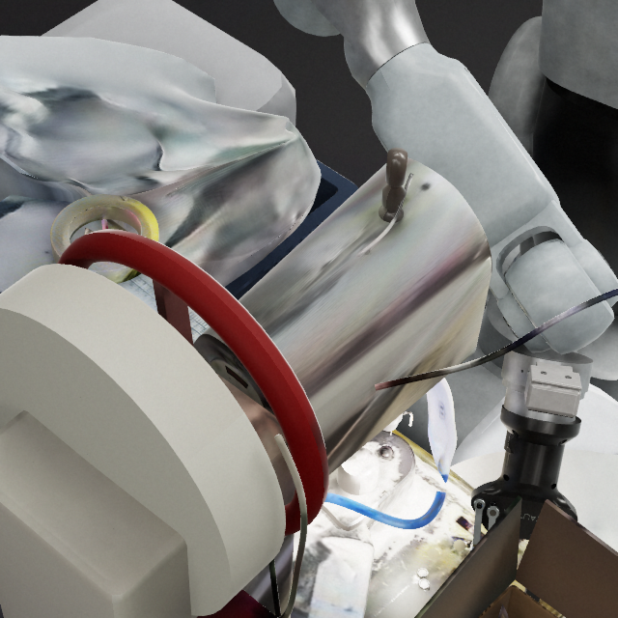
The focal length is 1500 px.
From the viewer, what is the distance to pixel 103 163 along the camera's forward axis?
1.625m

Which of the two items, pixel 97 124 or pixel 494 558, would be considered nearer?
pixel 494 558

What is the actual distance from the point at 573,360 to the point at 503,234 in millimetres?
124

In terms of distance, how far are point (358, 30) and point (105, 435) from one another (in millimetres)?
488

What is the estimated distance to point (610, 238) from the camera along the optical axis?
181.6 cm

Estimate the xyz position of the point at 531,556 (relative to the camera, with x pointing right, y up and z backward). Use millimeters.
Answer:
(166, -184, -1120)

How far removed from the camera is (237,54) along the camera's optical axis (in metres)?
1.954

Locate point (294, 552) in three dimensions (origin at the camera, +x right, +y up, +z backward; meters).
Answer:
(-0.013, -0.220, -1.355)

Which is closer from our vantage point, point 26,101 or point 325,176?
point 26,101

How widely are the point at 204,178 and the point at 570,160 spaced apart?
41.7 centimetres

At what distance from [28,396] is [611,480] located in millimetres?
731

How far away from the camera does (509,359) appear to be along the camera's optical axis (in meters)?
1.277

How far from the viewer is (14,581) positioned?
1076 mm

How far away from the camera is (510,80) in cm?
171.4

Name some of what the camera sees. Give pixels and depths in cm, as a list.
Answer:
- red machine wheel (280, 390): 96.5 cm
- tape roll (105, 205): 163.5 cm
- dark cord (611, 293): 108.1 cm

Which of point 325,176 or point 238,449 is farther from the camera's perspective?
point 325,176

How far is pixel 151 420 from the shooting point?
914 millimetres

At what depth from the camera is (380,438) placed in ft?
4.703
